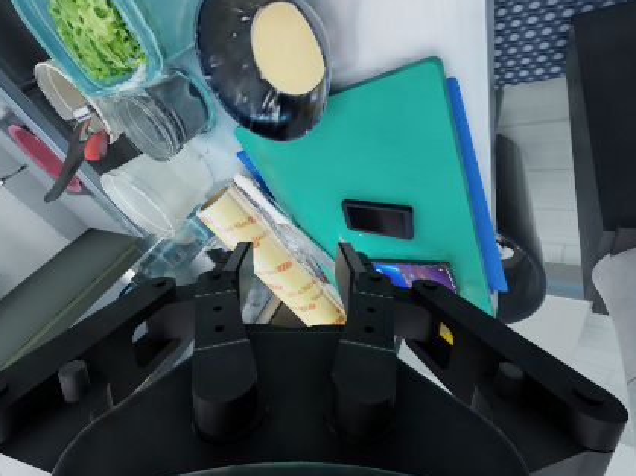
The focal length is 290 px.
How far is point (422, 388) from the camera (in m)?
0.064
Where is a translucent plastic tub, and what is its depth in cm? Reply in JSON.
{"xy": [152, 199], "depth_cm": 53.9}
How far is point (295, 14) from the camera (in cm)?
32.0
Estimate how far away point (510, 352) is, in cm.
7.4
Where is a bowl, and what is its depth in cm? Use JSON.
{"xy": [271, 58], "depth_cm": 37.1}
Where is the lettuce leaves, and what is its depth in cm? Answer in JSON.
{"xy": [92, 22], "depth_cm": 32.3}
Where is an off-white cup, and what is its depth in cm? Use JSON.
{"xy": [67, 98], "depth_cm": 53.4}
